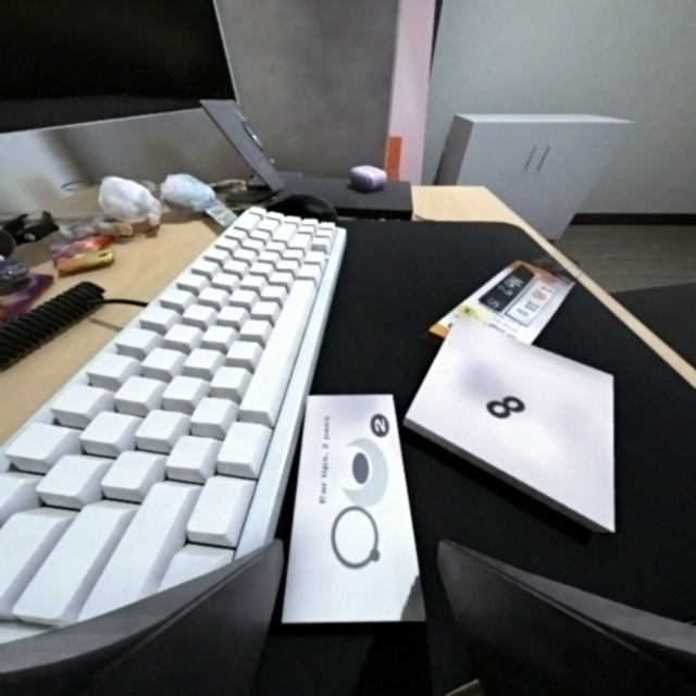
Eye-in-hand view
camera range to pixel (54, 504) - 3.6 inches
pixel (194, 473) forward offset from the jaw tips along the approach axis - 0.6 inches
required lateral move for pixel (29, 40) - left
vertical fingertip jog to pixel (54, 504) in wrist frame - up 0.6 inches
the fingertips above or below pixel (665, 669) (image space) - above
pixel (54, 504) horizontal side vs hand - left
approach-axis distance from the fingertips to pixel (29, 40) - 7.2 inches
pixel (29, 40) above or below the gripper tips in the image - above
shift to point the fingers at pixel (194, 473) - left 2.7 inches and up 0.8 inches
